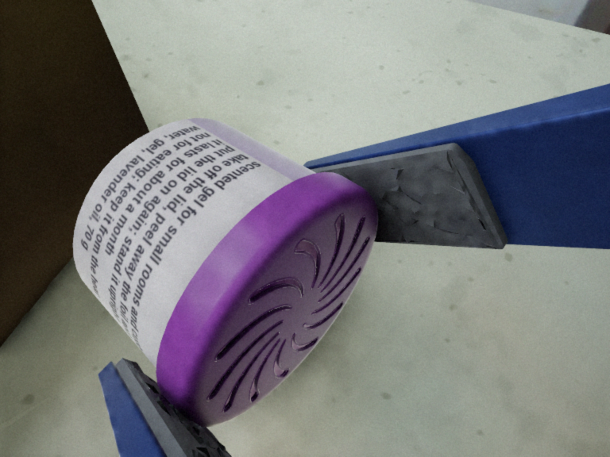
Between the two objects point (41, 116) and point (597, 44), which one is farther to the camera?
point (597, 44)

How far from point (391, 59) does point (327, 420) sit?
176mm

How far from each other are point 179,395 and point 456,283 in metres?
0.114

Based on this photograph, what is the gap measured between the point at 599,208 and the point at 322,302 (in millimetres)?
59

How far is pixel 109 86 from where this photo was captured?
14.2 cm

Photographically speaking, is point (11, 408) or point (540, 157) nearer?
point (540, 157)

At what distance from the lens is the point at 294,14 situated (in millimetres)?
231

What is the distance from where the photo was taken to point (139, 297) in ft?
0.247

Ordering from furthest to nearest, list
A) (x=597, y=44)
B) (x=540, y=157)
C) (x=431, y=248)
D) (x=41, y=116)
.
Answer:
(x=597, y=44), (x=431, y=248), (x=41, y=116), (x=540, y=157)

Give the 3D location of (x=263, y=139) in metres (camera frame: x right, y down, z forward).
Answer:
(-0.019, -0.041, 0.187)

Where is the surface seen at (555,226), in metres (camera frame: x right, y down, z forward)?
(0.044, 0.000, 0.072)

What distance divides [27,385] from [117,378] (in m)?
0.083

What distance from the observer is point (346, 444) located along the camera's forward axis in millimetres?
127

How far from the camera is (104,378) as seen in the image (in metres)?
0.083

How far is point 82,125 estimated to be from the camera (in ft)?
0.452

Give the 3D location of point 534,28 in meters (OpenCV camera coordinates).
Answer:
(0.127, -0.111, 0.225)

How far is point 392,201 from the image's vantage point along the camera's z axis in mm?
94

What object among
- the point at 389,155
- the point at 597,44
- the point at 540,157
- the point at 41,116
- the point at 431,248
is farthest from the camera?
the point at 597,44

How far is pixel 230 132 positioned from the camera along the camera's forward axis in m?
0.095

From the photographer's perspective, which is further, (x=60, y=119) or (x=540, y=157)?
(x=60, y=119)

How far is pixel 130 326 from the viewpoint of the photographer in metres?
0.081
